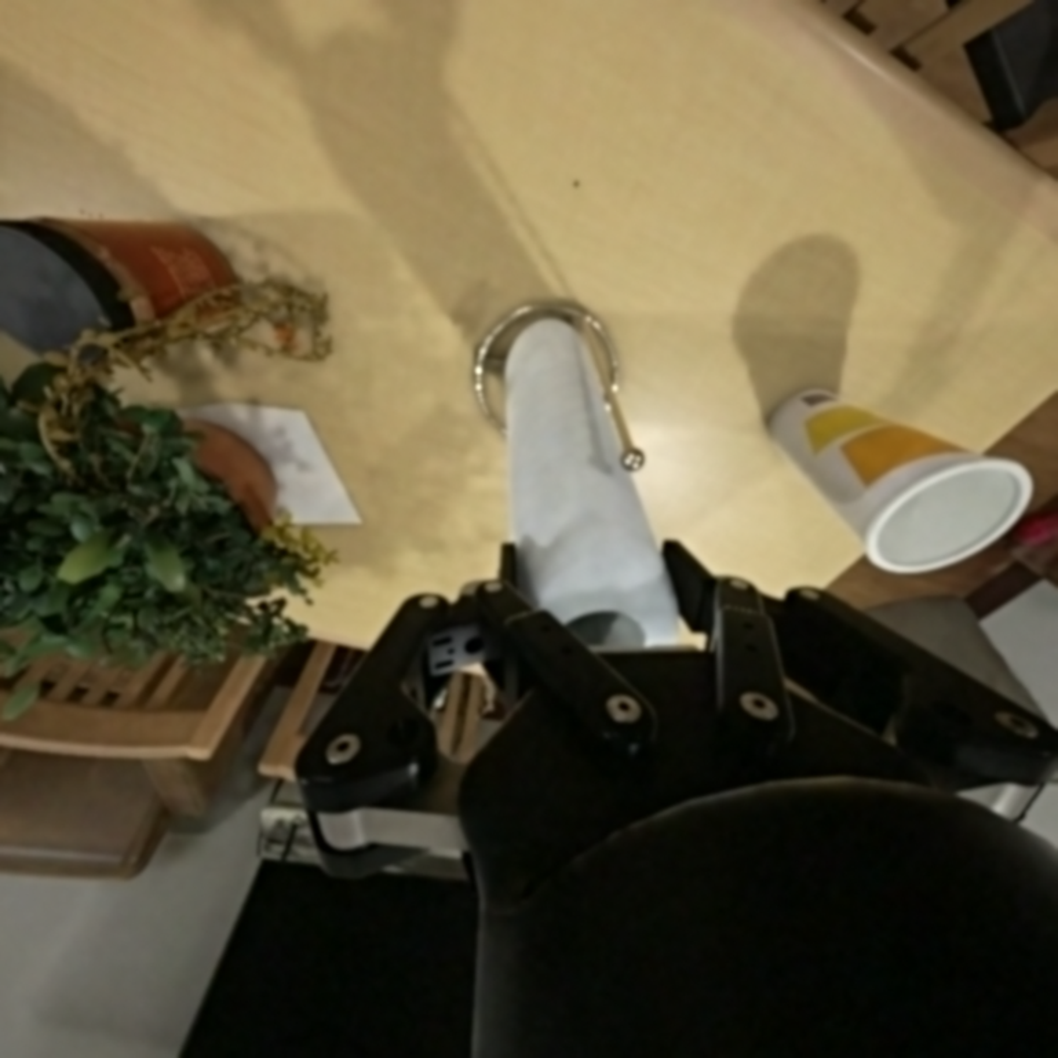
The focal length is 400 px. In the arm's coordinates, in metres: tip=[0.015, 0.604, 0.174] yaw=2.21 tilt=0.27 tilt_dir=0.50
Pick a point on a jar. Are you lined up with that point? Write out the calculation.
Jar: at (178, 272)
Spot straight below the gripper: (554, 379)
Offset right in the picture ≈ -0.266 m
Offset up in the picture ≈ 0.083 m
Picture right, in the arm's axes = (cos(yaw), sin(yaw)) = (cos(2.21), sin(2.21)) = (-0.597, 0.803)
Picture up, in the arm's axes = (-sin(yaw), cos(yaw)) = (-0.803, -0.597)
Move = offset right * picture right + offset up * picture up = -0.266 * (-0.597, 0.803) + 0.083 * (-0.803, -0.597) = (0.092, -0.263) m
Target = tip + move = (0.015, 0.604) + (0.092, -0.263) = (0.107, 0.341) m
Distance to move = sqrt(0.092^2 + (-0.263)^2) = 0.279 m
Lined up (within 0.02 m)? 0.279 >= 0.02, so no
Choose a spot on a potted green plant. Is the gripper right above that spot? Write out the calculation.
Potted green plant: at (81, 531)
Spot straight below the gripper: (554, 379)
Offset right in the picture ≈ -0.248 m
Offset up in the picture ≈ -0.014 m
Picture right, in the arm's axes = (cos(yaw), sin(yaw)) = (cos(2.21), sin(2.21)) = (-0.597, 0.803)
Picture up, in the arm's axes = (-sin(yaw), cos(yaw)) = (-0.803, -0.597)
Move = offset right * picture right + offset up * picture up = -0.248 * (-0.597, 0.803) + (-0.014) * (-0.803, -0.597) = (0.159, -0.191) m
Target = tip + move = (0.015, 0.604) + (0.159, -0.191) = (0.174, 0.413) m
Distance to move = sqrt(0.159^2 + (-0.191)^2) = 0.249 m
Lined up (within 0.02 m)? 0.249 >= 0.02, so no
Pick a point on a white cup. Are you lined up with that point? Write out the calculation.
White cup: at (896, 496)
Spot straight below the gripper: (554, 379)
Offset right in the picture ≈ 0.210 m
Offset up in the picture ≈ -0.017 m
Picture right, in the arm's axes = (cos(yaw), sin(yaw)) = (cos(2.21), sin(2.21)) = (-0.597, 0.803)
Picture up, in the arm's axes = (-sin(yaw), cos(yaw)) = (-0.803, -0.597)
Move = offset right * picture right + offset up * picture up = 0.210 * (-0.597, 0.803) + (-0.017) * (-0.803, -0.597) = (-0.112, 0.179) m
Target = tip + move = (0.015, 0.604) + (-0.112, 0.179) = (-0.097, 0.783) m
Distance to move = sqrt((-0.112)^2 + 0.179^2) = 0.211 m
Lined up (within 0.02 m)? 0.211 >= 0.02, so no
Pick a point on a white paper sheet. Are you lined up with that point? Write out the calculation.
White paper sheet: at (329, 502)
Spot straight below the gripper: (554, 379)
Offset right in the picture ≈ -0.249 m
Offset up in the picture ≈ -0.142 m
Picture right, in the arm's axes = (cos(yaw), sin(yaw)) = (cos(2.21), sin(2.21)) = (-0.597, 0.803)
Picture up, in the arm's axes = (-sin(yaw), cos(yaw)) = (-0.803, -0.597)
Move = offset right * picture right + offset up * picture up = -0.249 * (-0.597, 0.803) + (-0.142) * (-0.803, -0.597) = (0.263, -0.115) m
Target = tip + move = (0.015, 0.604) + (0.263, -0.115) = (0.278, 0.489) m
Distance to move = sqrt(0.263^2 + (-0.115)^2) = 0.287 m
Lined up (within 0.02 m)? 0.287 >= 0.02, so no
